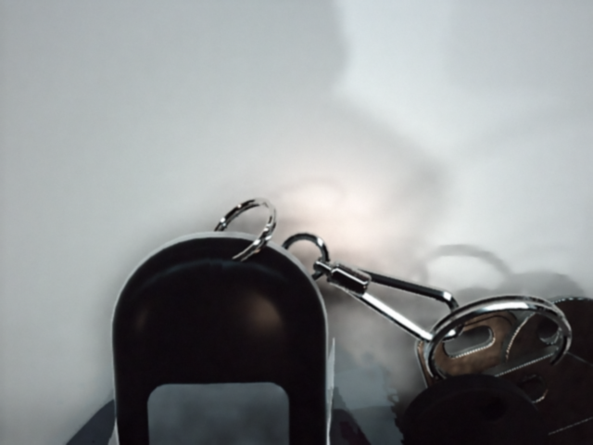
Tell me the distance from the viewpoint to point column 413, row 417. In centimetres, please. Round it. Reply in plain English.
Roughly 10 cm.

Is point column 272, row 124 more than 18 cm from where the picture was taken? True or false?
false

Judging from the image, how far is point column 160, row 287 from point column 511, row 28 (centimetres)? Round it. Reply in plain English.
It comes to 8 cm.

